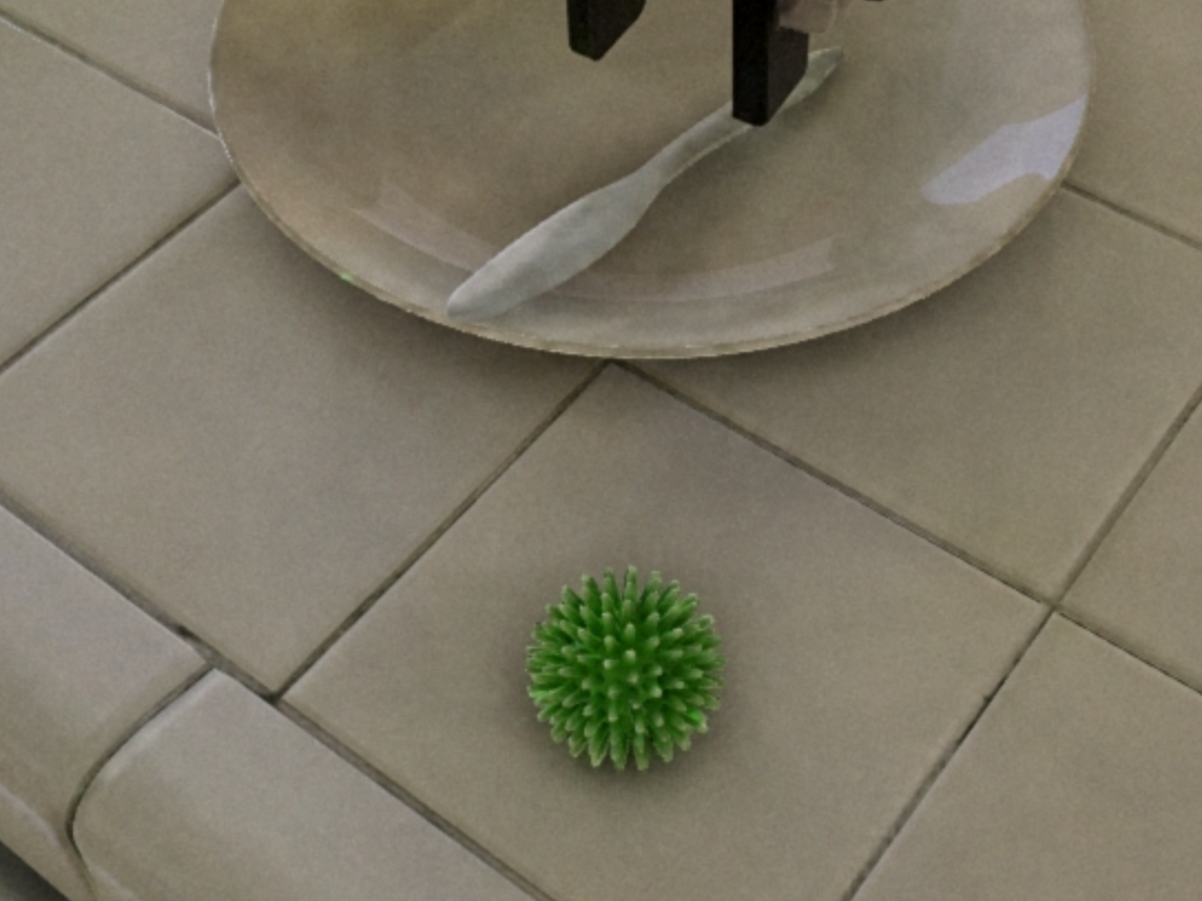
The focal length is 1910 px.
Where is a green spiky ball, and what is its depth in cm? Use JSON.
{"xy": [631, 687], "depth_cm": 34.7}
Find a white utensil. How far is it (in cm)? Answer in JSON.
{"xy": [609, 204], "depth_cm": 43.5}
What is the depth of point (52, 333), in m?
0.448
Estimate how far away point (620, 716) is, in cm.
34.8
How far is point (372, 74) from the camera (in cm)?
49.4
